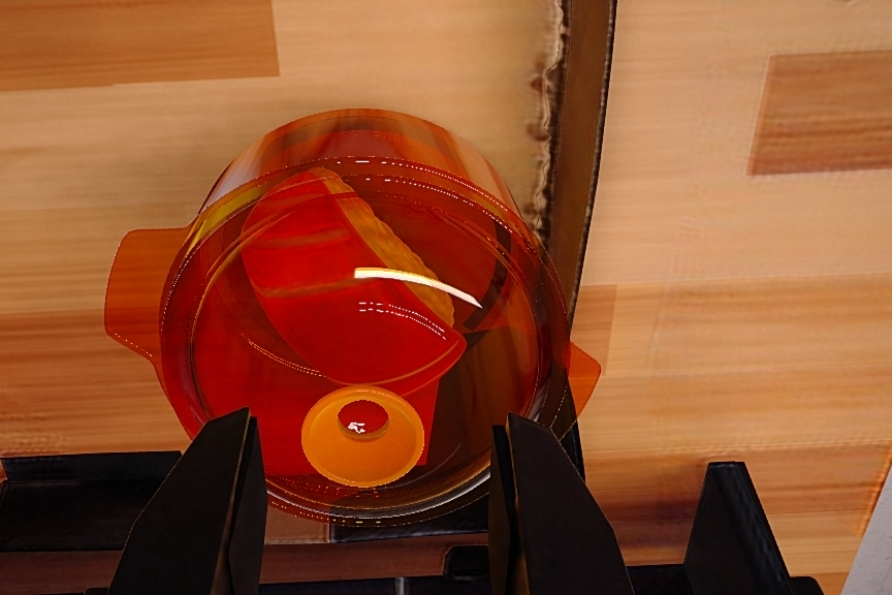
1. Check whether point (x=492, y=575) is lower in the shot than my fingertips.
yes
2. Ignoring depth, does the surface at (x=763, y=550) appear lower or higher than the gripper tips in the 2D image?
lower
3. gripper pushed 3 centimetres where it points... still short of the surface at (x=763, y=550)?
yes
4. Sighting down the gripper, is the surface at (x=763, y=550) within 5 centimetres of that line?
no
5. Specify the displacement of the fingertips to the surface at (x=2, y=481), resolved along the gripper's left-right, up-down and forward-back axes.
11.1 centimetres left, 7.2 centimetres down, 6.9 centimetres forward
